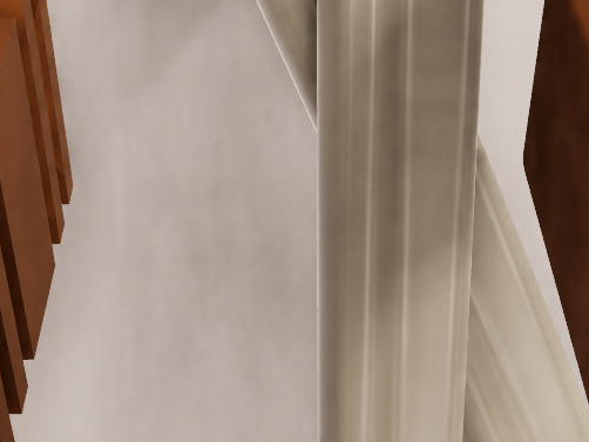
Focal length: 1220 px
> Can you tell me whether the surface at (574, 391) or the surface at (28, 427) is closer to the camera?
The nearer one is the surface at (574, 391).
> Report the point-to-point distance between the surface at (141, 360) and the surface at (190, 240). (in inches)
About 0.5in apart.
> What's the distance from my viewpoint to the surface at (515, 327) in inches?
The depth is 3.6in.
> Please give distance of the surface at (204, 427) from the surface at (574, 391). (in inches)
1.8in or so.
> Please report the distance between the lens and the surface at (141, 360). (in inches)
4.8in.
